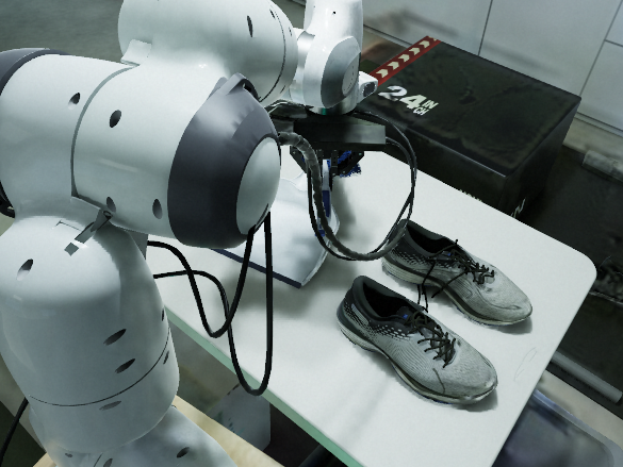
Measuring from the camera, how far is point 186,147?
0.308 metres

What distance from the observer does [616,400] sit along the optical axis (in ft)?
5.391

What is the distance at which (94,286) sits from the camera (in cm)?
31.6

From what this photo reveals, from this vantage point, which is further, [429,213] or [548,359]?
[429,213]

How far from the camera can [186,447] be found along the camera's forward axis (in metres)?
0.484

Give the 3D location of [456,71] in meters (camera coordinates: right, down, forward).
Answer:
(0.609, -0.679, 2.115)

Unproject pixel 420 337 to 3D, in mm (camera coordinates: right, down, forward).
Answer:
(171, 164, 792)

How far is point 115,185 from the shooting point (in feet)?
1.055

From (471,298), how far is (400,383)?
7.62 inches

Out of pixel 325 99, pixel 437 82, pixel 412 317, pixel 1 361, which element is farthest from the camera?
pixel 437 82

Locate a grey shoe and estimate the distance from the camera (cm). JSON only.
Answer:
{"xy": [491, 304], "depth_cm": 86.5}

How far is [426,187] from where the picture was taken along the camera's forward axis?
1129mm

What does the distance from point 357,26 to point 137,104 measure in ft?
1.575

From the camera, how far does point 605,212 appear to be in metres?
2.246

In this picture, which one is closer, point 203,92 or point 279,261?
point 203,92

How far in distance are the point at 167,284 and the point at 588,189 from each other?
211.5cm

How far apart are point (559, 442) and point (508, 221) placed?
0.711m

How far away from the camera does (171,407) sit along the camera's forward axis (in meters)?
0.534
